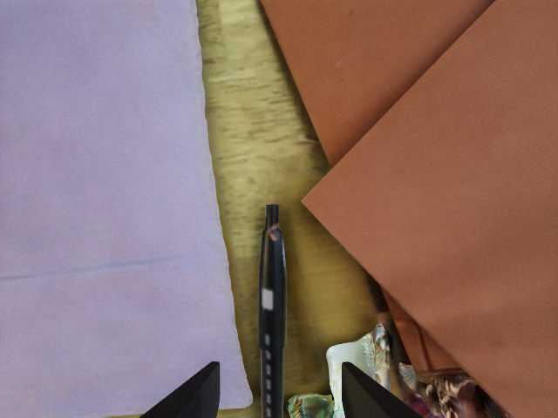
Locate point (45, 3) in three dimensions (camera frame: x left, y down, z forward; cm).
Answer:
(9.2, -8.2, 8.0)

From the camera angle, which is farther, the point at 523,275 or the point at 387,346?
the point at 387,346

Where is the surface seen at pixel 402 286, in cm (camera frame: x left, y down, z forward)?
(-4.4, 2.8, 7.3)

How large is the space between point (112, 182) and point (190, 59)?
0.201 feet

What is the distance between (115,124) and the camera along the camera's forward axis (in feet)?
0.279

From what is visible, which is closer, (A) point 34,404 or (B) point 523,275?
(B) point 523,275

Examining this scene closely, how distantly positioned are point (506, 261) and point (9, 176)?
19.0 cm

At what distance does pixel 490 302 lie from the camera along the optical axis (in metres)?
0.065

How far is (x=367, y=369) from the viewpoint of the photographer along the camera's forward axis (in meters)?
0.099

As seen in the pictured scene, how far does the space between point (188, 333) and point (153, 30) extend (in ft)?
0.430

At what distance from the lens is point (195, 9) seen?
81 millimetres

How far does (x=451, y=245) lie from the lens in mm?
66

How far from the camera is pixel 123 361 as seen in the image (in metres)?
0.096

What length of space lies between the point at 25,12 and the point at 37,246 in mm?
96

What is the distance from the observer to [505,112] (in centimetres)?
5.8

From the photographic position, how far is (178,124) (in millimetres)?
85
